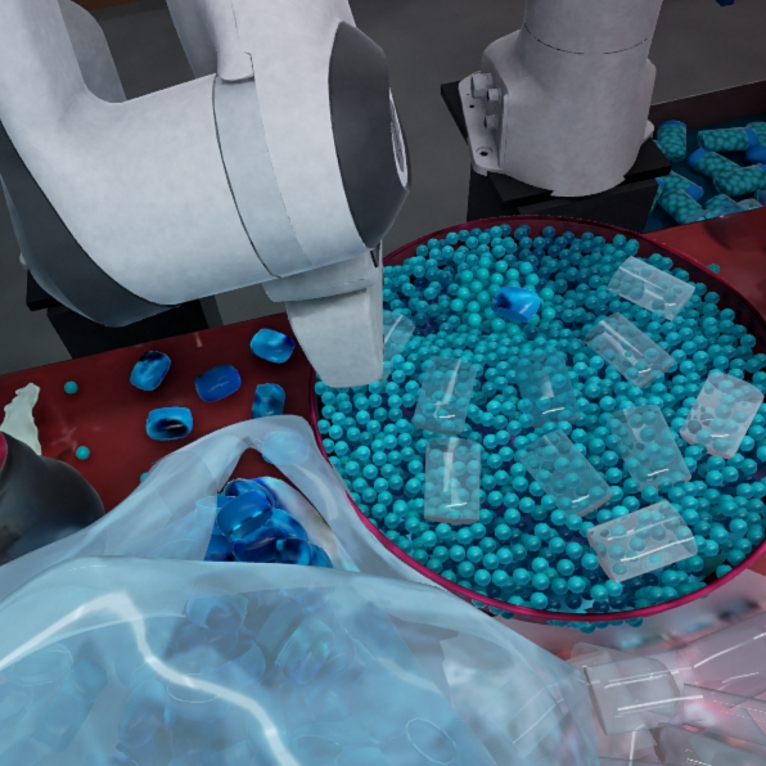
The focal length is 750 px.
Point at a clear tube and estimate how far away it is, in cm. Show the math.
Location: (638, 692)
Edges: (596, 702), (697, 683)
Size in pixels = √((697 - 596)² + (702 - 683)²) = 103 px
True size ≈ 5.5 cm
Distance = focal length · true size / size in pixels = 750 · 5.5 / 103 = 40.0 cm
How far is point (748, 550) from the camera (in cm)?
46.6
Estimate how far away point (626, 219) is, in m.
0.760
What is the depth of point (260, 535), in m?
0.498
